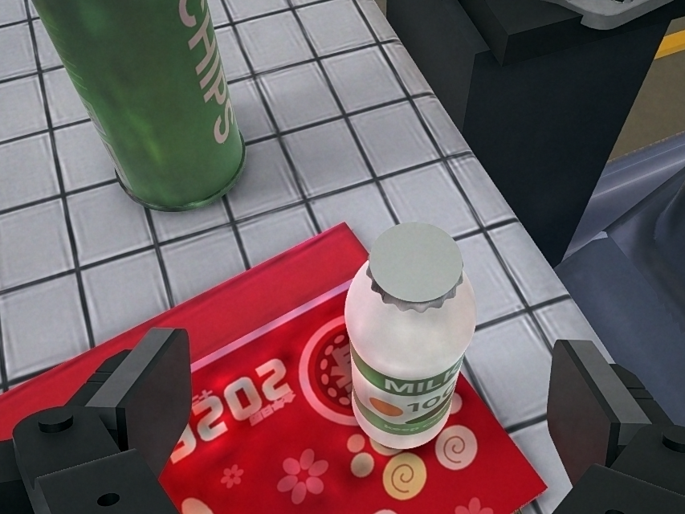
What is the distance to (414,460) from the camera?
0.879 ft

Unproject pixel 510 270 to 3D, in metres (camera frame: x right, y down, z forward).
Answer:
(0.079, 0.006, 0.323)

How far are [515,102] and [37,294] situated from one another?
0.308 m

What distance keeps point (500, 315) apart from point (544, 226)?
326 mm

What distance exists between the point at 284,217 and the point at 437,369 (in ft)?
0.547

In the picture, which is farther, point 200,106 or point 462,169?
point 462,169

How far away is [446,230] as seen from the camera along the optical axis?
33.5 cm

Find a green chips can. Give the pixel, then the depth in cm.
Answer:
(119, 71), 26.8 cm

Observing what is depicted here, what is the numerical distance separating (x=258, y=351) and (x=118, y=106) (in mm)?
116

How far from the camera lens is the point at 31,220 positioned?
0.347 metres

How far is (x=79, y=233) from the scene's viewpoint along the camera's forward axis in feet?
1.123

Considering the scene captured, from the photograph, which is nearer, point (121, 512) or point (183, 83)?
point (121, 512)

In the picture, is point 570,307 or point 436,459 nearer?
point 436,459

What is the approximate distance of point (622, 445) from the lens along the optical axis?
11.1 centimetres

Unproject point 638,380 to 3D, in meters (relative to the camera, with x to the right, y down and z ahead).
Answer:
(0.058, 0.024, 0.133)

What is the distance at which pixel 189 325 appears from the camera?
0.305 meters

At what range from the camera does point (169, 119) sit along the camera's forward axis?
29.5 centimetres

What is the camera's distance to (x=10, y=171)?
0.364 metres
